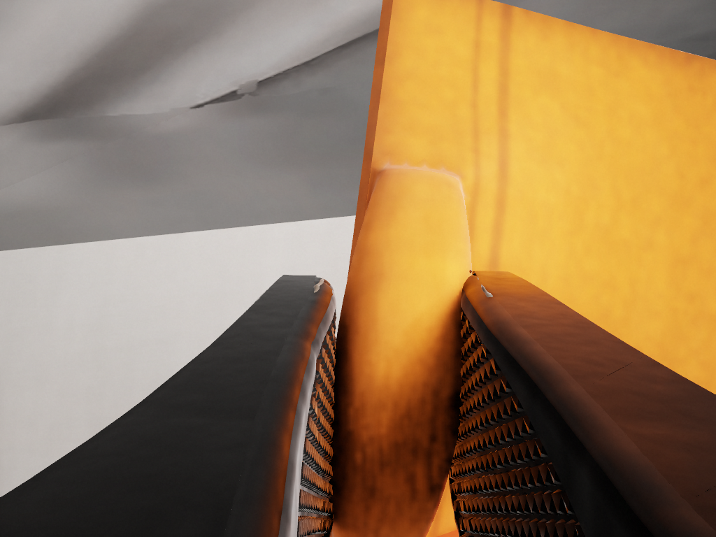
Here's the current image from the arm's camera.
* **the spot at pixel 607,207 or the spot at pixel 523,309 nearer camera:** the spot at pixel 523,309
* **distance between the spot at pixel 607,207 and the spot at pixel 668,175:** 0.6 inches
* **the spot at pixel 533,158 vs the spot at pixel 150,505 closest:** the spot at pixel 150,505
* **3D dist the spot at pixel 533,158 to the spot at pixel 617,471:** 2.7 inches
